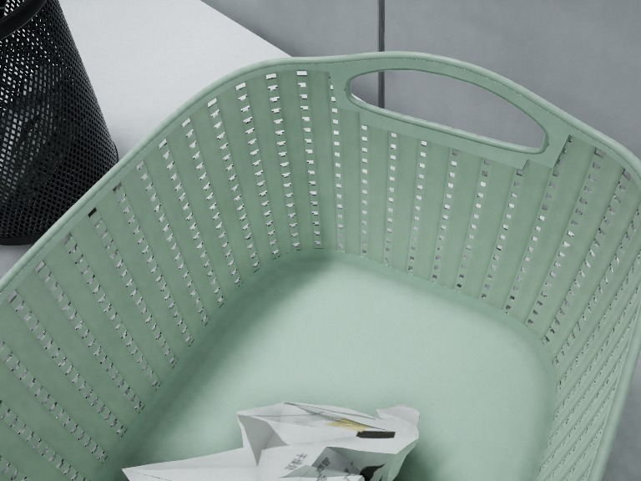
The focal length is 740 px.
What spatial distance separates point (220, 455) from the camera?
0.24 meters

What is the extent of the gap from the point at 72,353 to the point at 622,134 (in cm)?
20.5

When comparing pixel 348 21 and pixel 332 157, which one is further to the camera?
pixel 348 21

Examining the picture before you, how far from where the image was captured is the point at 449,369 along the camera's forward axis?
272 mm

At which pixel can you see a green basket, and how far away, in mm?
(470,371), 271 mm

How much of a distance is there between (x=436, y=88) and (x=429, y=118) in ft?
0.07

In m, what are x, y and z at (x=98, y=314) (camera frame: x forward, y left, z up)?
(0.234, 0.070, -0.023)

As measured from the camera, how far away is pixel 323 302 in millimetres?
296

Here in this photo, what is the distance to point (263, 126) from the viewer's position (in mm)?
267

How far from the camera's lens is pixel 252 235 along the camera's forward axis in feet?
0.96

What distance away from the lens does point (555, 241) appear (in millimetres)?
248

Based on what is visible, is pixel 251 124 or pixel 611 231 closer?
pixel 611 231

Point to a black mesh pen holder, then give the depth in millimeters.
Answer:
(89, 157), 324 millimeters

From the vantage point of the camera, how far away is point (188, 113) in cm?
24.0

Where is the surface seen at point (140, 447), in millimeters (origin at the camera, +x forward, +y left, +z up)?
(262, 64, -73)

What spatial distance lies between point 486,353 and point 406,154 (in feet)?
0.26

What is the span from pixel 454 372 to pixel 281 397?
64 millimetres

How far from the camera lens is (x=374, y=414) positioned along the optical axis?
0.26 m

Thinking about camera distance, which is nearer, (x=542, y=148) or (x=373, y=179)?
(x=542, y=148)
